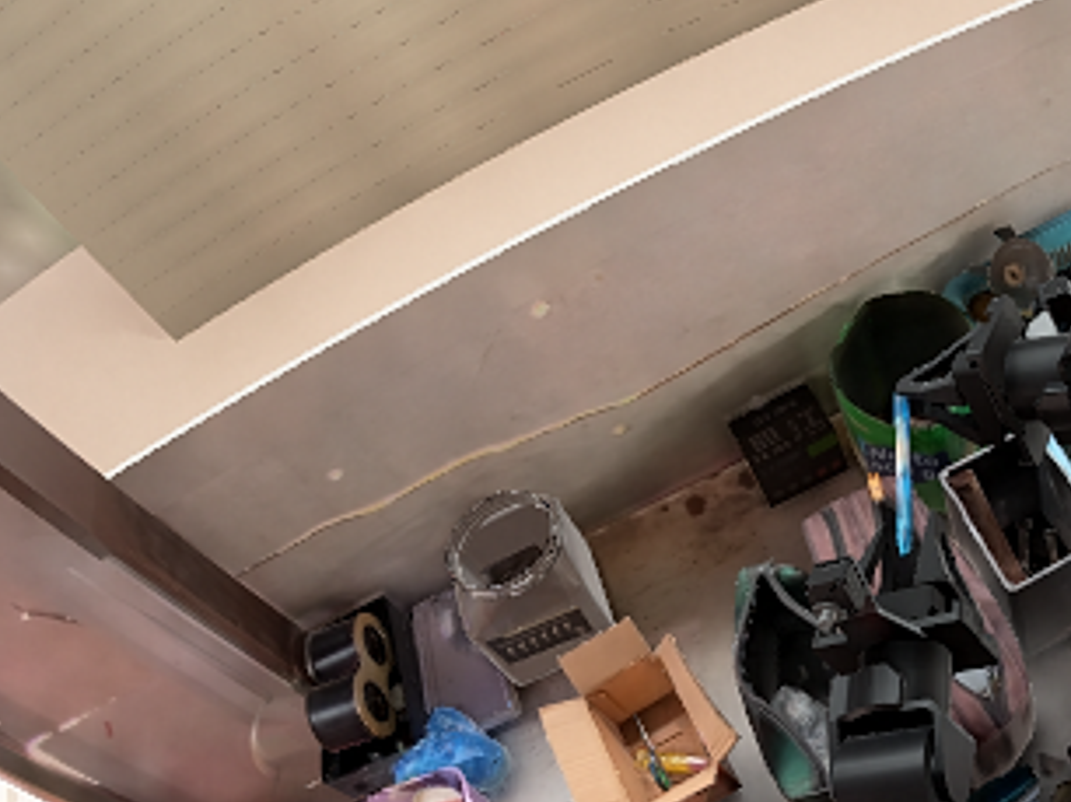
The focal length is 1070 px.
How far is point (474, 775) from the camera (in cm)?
104.3
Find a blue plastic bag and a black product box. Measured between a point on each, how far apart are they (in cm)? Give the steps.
Blue plastic bag: pixel (460, 744), depth ≈ 101.4 cm
Black product box: pixel (775, 446), depth ≈ 109.6 cm
Gap in the image plane ≈ 42.8 cm
Depth gap = 109.6 - 101.4 = 8.2 cm
Distance = √(gap in the image plane² + depth gap²) = √(42.8² + 8.2²) = 43.6 cm
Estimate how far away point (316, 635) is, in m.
1.131
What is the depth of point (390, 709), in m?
1.117
